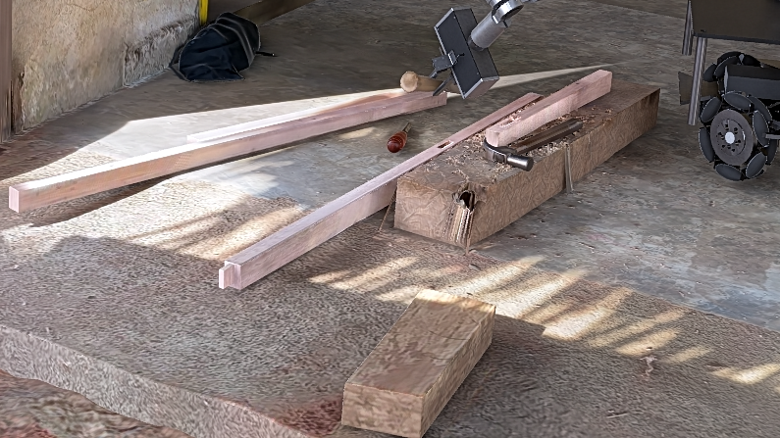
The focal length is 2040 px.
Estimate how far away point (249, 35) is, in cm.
465.3
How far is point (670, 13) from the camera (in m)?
5.176
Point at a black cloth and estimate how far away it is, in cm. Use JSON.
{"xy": [224, 57], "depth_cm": 450.9}
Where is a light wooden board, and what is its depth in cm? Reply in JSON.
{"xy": [258, 140], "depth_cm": 403.3}
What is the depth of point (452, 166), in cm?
374.6
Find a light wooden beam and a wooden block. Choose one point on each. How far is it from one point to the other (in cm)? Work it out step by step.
Light wooden beam: at (574, 96), depth ≈ 410.4 cm
Wooden block: at (400, 363), depth ≈ 307.8 cm
Difference across the image ≈ 56.2 cm
Depth difference = 410.4 - 307.8 = 102.6 cm
Distance = √(difference across the image² + depth difference²) = √(56.2² + 102.6²) = 117.0 cm
